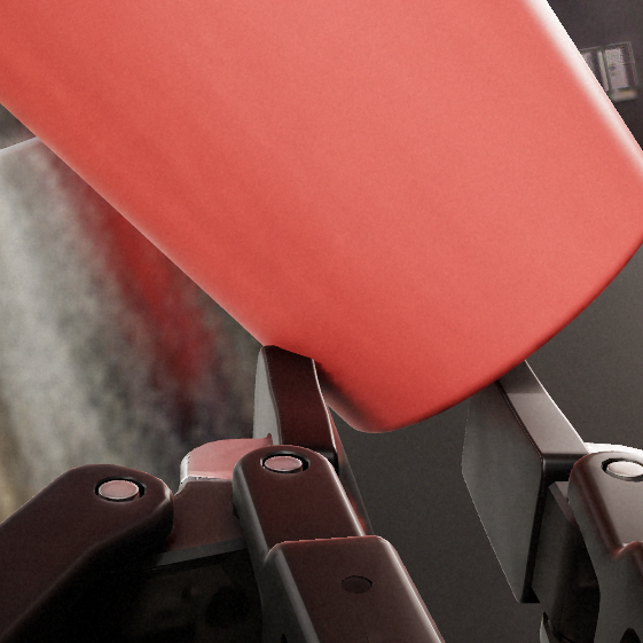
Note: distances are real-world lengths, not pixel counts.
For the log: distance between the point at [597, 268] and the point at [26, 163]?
Approximately 11.0 centimeters
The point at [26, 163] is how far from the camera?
Approximately 20.7 centimeters
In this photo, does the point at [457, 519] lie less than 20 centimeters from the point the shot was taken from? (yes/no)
No
